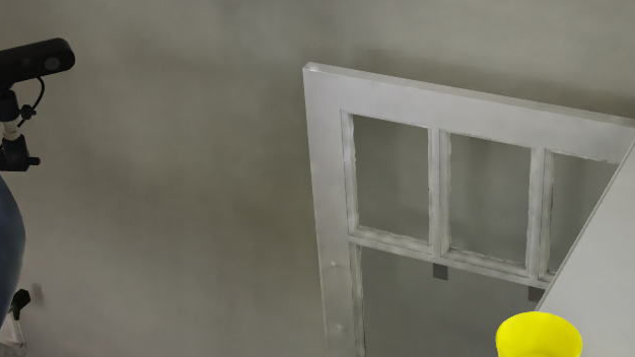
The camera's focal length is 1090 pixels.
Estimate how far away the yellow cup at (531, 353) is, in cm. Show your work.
Actual size ~ 5.4 cm
Edge pixels: (498, 353), (580, 353)
Apparent size = 580 - 498 = 82 px
Distance from the camera = focal length * actual size / apparent size = 1090 * 5.4 / 82 = 71.8 cm
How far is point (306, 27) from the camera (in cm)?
149.4
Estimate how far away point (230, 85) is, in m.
1.61
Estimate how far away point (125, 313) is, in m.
2.02
